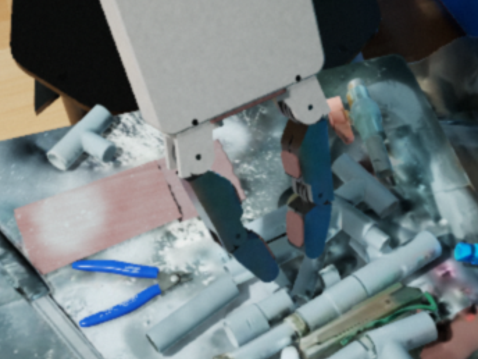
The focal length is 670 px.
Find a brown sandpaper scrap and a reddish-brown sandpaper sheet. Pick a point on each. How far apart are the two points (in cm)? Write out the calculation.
Brown sandpaper scrap: at (450, 338), depth: about 66.3 cm
Reddish-brown sandpaper sheet: at (103, 220), depth: about 72.7 cm
Gap across the image: about 37.8 cm
Depth gap = 72.7 - 66.3 = 6.4 cm
Total distance = sqrt(gap across the image^2 + depth gap^2) = sqrt(37.8^2 + 6.4^2) = 38.3 cm
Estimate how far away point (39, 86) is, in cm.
103.8
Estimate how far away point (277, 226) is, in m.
0.685
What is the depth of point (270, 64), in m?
0.534
